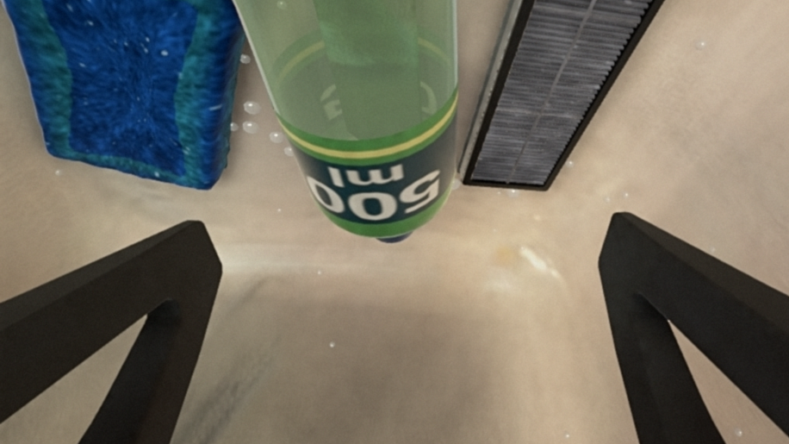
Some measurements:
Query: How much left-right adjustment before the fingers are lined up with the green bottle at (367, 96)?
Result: For the fingers to line up with the green bottle at (367, 96), the hand should shift 0.5 inches left.
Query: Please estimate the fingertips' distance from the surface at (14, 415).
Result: The distance from the fingertips to the surface at (14, 415) is 9.1 inches.
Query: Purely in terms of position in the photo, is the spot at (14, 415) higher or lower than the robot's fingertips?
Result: In the photo, the spot at (14, 415) appears lower than the robot's fingertips.
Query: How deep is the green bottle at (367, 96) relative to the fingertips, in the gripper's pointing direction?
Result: The green bottle at (367, 96) lies ahead of the gripper tips, along the gripper axis, by 1.6 inches.
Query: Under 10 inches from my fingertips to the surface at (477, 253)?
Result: Yes.
